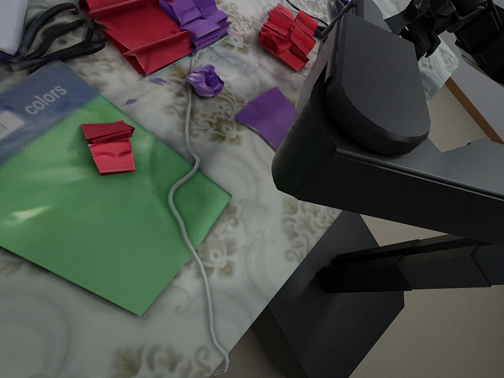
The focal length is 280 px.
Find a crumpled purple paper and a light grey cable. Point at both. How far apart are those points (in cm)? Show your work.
Crumpled purple paper: at (200, 79), depth ≈ 44.8 cm
Light grey cable: at (210, 328), depth ≈ 35.6 cm
Difference in the image plane ≈ 35.6 cm
Depth difference = 44.8 - 35.6 = 9.2 cm
Straight-line distance = √(difference in the image plane² + depth difference²) = √(35.6² + 9.2²) = 36.8 cm
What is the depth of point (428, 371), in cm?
142.5
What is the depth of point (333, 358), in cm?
95.6
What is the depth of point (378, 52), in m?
0.243
